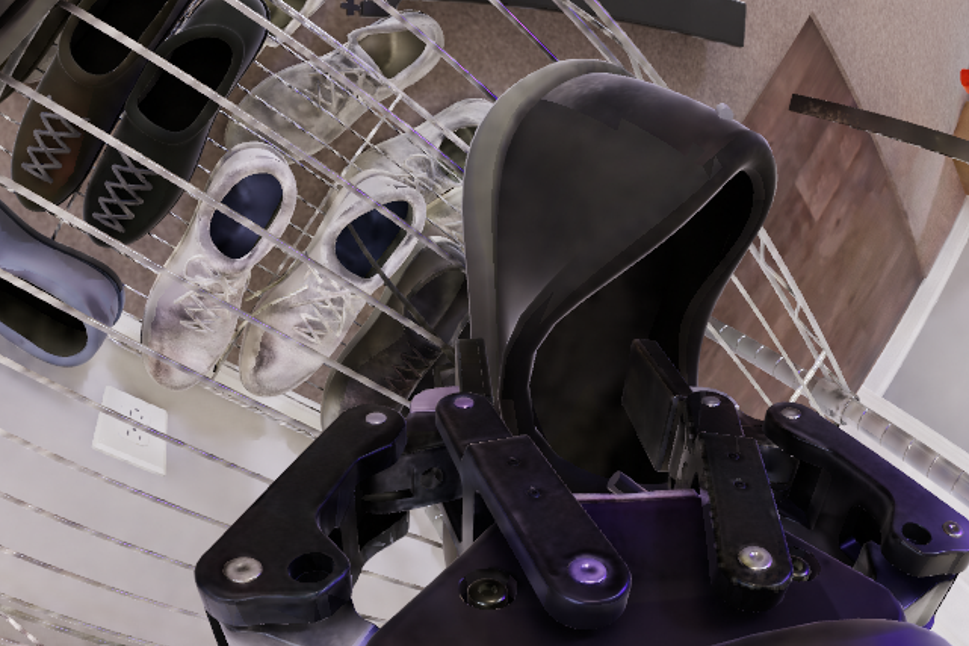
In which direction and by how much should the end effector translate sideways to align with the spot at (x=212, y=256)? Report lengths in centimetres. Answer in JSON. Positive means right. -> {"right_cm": -24.2}
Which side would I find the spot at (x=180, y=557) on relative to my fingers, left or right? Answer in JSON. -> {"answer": "left"}
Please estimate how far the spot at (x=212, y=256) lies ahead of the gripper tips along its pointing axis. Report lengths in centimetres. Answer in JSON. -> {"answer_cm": 35.1}
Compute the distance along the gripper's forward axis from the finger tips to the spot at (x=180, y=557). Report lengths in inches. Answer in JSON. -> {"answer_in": 6.9}
